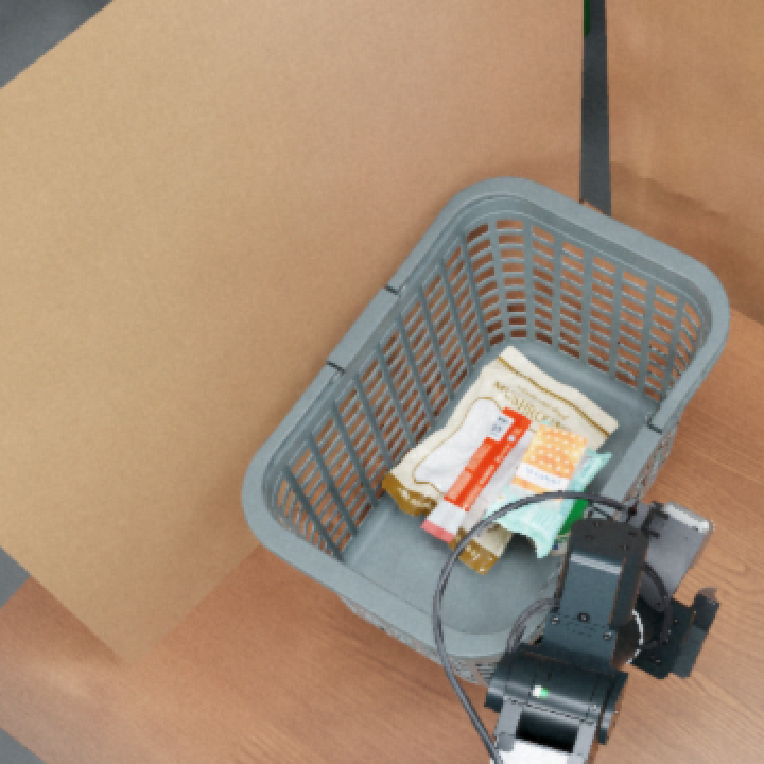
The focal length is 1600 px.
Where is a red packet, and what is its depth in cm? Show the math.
Position in the image: (499, 433)
Edge pixels: (435, 535), (518, 413)
Apparent span = sqrt((518 - 435)**2 + (535 - 413)**2) = 148 px
Real span ~ 15.9 cm
Distance from the camera = focal length * real span / apparent span = 1600 * 15.9 / 148 = 171.9 cm
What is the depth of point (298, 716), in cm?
156.3
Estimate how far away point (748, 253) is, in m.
1.68
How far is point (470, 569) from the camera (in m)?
1.61
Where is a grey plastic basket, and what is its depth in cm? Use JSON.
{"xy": [389, 582], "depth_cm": 160.0}
